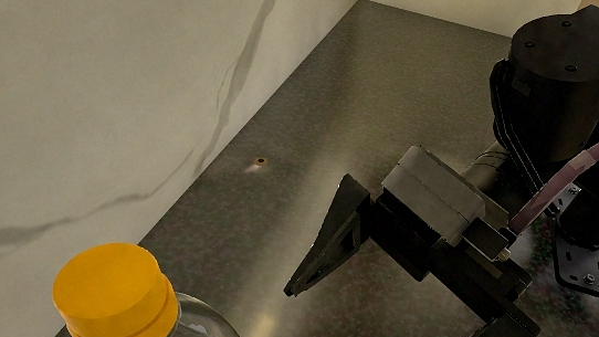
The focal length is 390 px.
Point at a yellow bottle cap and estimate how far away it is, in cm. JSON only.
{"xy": [91, 295], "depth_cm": 11.5}
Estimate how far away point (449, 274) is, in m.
0.232
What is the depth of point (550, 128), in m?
0.213
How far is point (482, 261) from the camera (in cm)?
21.6
